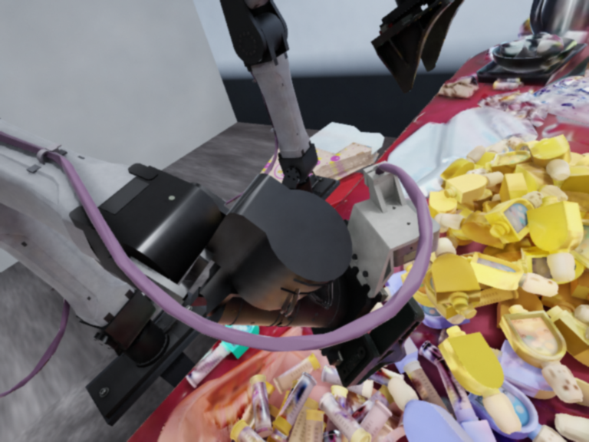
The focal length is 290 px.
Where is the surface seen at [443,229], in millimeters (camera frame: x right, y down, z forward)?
(272, 16, 537)

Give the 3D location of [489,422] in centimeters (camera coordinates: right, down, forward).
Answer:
(22.7, 23.4, 34.3)

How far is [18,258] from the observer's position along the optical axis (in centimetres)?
34.1

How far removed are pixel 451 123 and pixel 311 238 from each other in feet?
2.934

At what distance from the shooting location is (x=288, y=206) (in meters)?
0.164

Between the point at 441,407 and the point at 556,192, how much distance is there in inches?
14.78

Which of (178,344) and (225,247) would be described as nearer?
(225,247)

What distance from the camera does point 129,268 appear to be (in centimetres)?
15.7

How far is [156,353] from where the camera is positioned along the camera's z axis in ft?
1.645

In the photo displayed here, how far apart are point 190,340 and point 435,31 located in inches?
25.55

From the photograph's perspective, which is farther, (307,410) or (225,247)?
(307,410)

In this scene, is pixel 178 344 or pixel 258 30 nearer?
pixel 258 30

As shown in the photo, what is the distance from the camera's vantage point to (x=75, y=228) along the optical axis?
193mm

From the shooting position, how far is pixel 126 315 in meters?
0.424

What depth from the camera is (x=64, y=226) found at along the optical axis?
0.663 ft

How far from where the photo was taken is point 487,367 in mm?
345

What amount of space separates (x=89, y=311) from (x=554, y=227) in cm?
62.2
